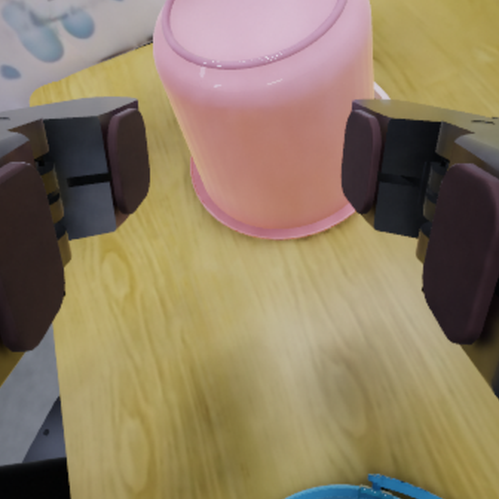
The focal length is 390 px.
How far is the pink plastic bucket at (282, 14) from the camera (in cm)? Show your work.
Physical span ≈ 14.8 cm
Opposite edges: (178, 120), (372, 58)
Span in pixels = √((372 - 178)² + (120 - 58)²) = 204 px
Distance = focal length · physical span / span in pixels = 390 · 14.8 / 204 = 28.3 cm
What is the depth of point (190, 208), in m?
0.419
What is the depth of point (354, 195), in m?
0.129
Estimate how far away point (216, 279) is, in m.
0.378
